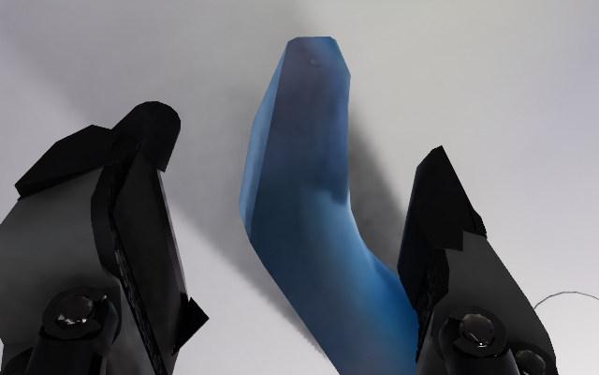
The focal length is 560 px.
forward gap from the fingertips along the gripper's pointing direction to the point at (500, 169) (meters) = 0.058
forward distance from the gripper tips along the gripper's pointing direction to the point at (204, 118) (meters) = 0.084
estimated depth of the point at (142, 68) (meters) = 0.226
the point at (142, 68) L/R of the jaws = left
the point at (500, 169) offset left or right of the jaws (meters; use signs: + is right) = +0.078
